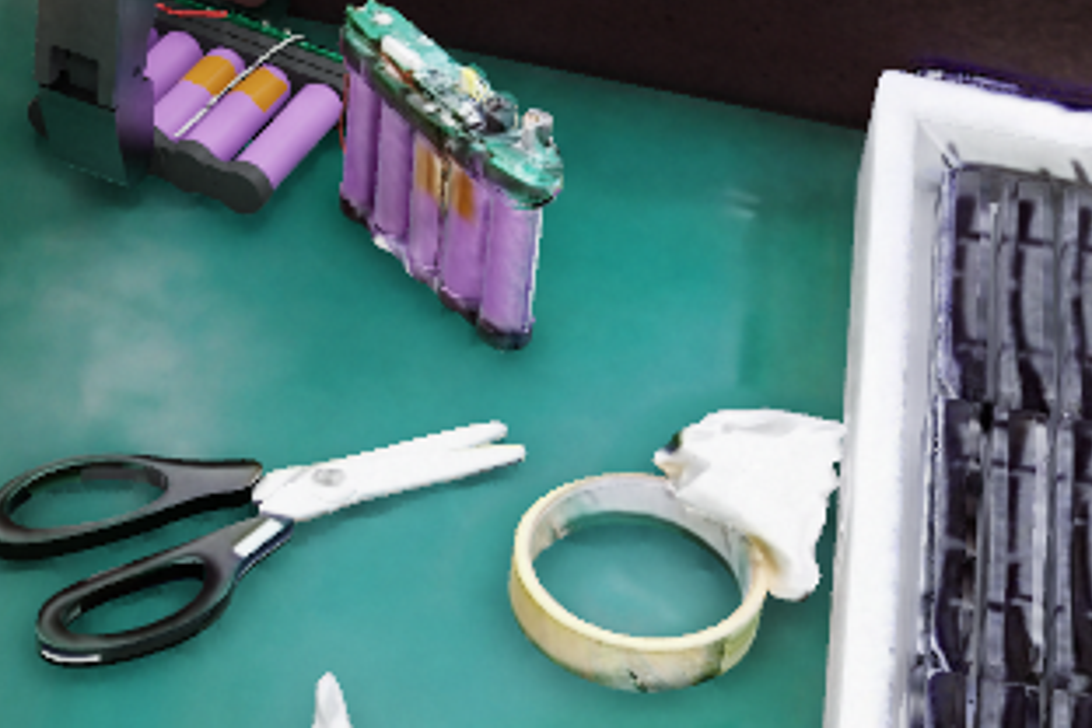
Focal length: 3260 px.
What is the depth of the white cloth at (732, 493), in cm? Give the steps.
True span ~ 5.5 cm
Edge pixels: (672, 481), (825, 513)
Span in pixels = sqrt((825 - 672)**2 + (513 - 481)**2) = 156 px
Depth = focal length * true span / span in pixels = 3260 * 5.5 / 156 = 114.9 cm
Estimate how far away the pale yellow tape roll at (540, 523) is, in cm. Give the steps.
True span ~ 8.6 cm
Edge pixels: (511, 561), (762, 603)
Span in pixels = sqrt((762 - 511)**2 + (603 - 561)**2) = 254 px
Depth = focal length * true span / span in pixels = 3260 * 8.6 / 254 = 110.4 cm
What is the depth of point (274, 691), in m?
1.07
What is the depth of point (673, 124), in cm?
134.9
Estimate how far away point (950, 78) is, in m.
1.34
